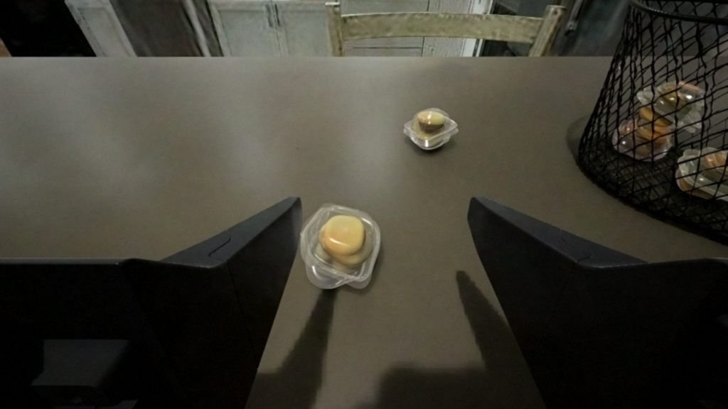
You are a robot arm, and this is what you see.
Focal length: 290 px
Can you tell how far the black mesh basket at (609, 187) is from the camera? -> 21.4cm
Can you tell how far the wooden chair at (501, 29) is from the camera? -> 59.7cm
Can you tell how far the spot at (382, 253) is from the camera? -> 17.5cm
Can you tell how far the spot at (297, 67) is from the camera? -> 41.2cm
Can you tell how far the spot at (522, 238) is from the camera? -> 7.9cm
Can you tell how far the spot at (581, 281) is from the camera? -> 6.1cm
